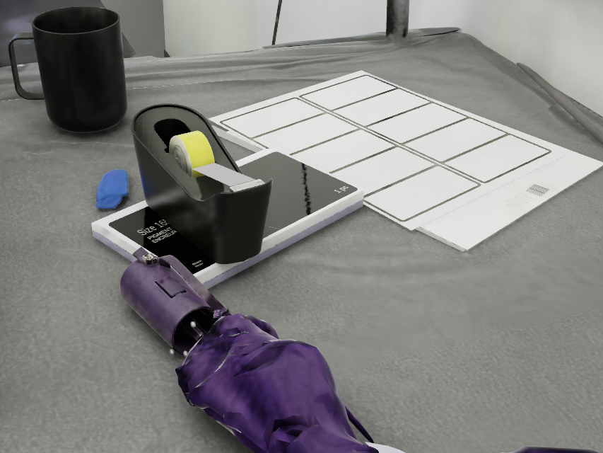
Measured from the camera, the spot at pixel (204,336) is 525 millimeters away.
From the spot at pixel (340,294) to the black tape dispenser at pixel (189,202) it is 129 millimeters.
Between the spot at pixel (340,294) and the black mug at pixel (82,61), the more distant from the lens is the black mug at pixel (82,61).
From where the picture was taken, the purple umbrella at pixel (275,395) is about 463 millimeters away.
